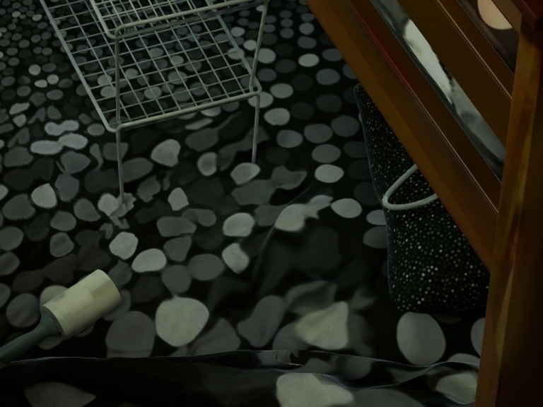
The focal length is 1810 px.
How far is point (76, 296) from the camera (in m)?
2.57
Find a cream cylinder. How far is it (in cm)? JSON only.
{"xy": [73, 314], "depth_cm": 256.1}
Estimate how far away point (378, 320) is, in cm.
254.4
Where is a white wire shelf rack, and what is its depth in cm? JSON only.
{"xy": [116, 37], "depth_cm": 249.0}
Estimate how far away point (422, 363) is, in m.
2.52
